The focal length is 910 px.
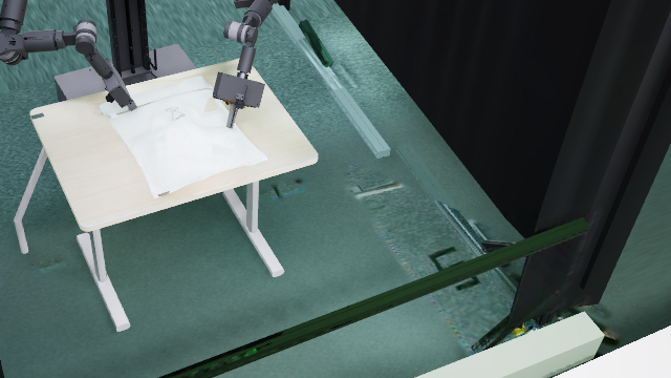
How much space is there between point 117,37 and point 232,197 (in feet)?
2.52

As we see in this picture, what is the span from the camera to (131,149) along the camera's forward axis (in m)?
2.95

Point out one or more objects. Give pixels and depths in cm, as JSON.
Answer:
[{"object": "white cloth", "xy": [191, 154], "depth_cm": 291.4}]

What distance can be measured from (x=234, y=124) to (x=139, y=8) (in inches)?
28.74

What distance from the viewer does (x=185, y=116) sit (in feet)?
9.94

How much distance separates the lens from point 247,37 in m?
2.98

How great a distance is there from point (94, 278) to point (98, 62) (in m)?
0.86

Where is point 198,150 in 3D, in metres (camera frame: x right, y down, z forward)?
(-0.440, -0.123, 2.929)

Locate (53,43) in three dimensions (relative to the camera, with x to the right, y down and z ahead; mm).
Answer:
(-874, -451, 2824)

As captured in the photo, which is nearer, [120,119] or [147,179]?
[147,179]

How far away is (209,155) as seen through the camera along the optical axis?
2927 millimetres

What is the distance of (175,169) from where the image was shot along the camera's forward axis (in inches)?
113.19

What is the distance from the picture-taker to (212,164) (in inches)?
114.72

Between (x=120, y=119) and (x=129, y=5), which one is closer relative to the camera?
(x=120, y=119)

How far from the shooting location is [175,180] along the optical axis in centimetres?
285.5

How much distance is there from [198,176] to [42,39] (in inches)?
25.17

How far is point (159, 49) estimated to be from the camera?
12.646ft

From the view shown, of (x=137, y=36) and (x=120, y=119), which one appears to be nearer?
(x=120, y=119)
